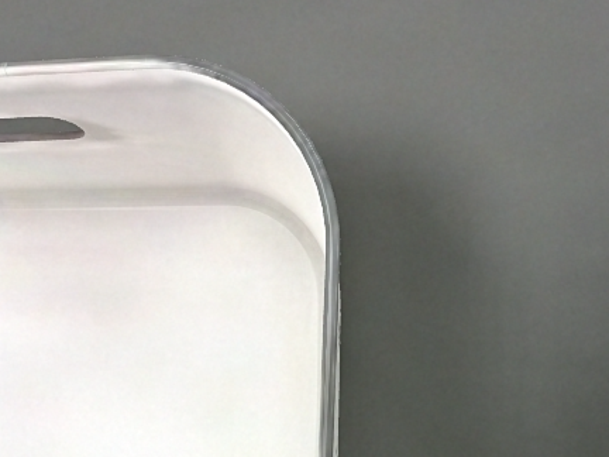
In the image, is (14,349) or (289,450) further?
(14,349)

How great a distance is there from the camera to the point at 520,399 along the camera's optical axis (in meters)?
0.210

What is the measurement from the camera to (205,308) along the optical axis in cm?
23.1

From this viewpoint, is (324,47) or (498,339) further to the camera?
(324,47)

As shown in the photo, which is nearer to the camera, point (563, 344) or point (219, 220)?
point (563, 344)

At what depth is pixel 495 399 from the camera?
0.692 ft

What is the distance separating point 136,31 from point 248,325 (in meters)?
0.113

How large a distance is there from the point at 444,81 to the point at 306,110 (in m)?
0.046

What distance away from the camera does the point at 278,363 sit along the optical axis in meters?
0.223

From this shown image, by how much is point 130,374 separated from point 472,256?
11.7cm

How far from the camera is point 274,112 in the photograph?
139 millimetres

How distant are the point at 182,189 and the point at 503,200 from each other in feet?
0.339

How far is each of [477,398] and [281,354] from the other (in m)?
0.062

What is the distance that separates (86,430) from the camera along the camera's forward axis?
0.232 m

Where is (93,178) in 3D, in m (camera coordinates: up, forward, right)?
(0.016, 0.227, -0.067)

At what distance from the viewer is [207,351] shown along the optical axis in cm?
22.8

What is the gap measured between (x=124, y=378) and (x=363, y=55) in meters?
0.132

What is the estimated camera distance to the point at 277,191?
0.694 feet

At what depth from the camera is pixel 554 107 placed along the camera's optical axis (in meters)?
0.221

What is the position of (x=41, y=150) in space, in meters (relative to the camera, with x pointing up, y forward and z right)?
(0.022, 0.202, -0.074)

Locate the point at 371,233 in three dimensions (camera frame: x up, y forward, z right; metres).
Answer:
(-0.002, 0.227, 0.021)
